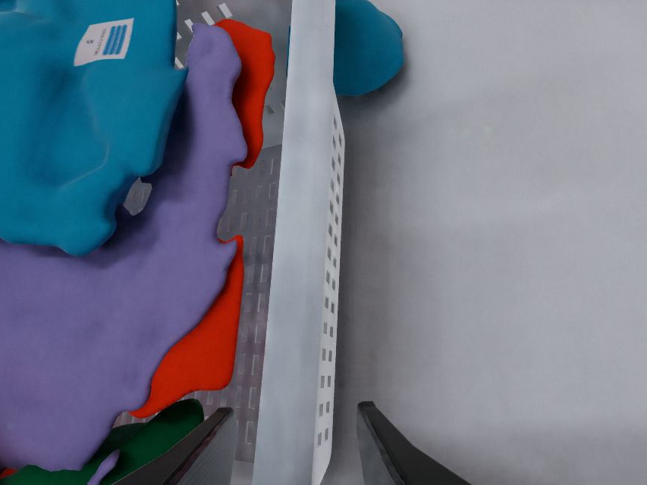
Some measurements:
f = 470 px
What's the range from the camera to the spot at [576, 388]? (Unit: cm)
about 16.7 cm
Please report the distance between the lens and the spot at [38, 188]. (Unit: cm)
about 15.3 cm
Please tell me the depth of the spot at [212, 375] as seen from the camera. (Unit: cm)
about 13.0 cm
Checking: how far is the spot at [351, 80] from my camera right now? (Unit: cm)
about 21.9 cm
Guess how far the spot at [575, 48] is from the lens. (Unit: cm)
about 20.3 cm
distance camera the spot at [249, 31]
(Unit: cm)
about 19.1 cm
